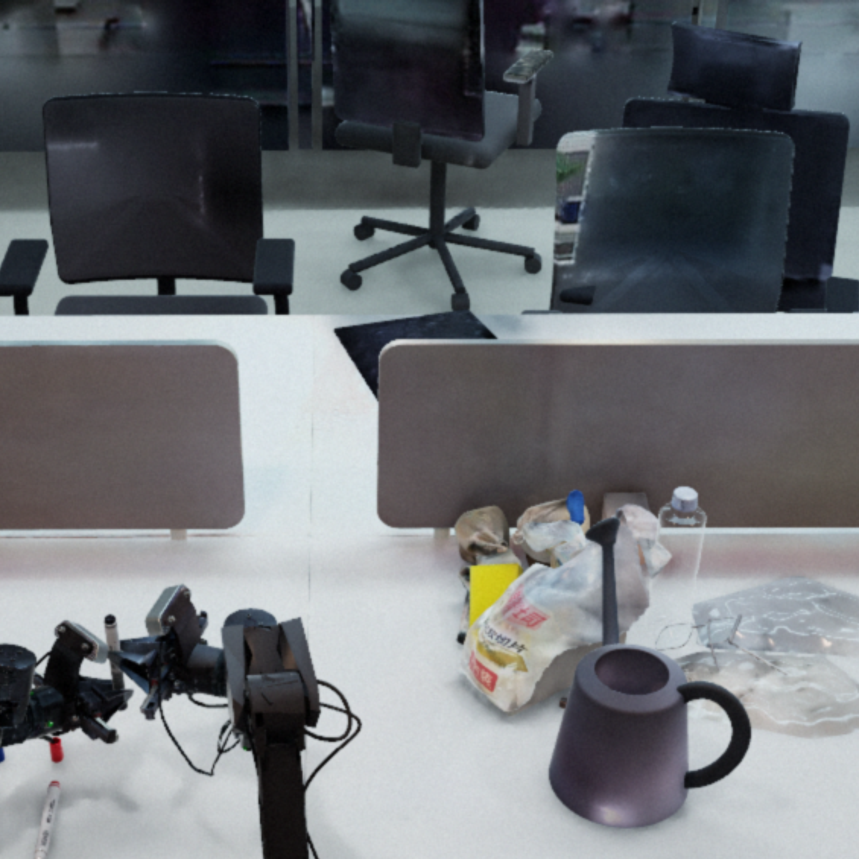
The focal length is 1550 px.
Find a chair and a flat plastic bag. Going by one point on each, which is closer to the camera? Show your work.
Chair: at (190, 222), depth ≈ 354.4 cm
Flat plastic bag: at (788, 613), depth ≈ 218.6 cm
Depths: 218.6 < 354.4
Closer to the camera: flat plastic bag
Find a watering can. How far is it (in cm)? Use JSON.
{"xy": [637, 709], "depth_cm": 178.4}
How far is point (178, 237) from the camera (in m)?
3.574
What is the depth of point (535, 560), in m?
2.257
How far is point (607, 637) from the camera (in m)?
1.982
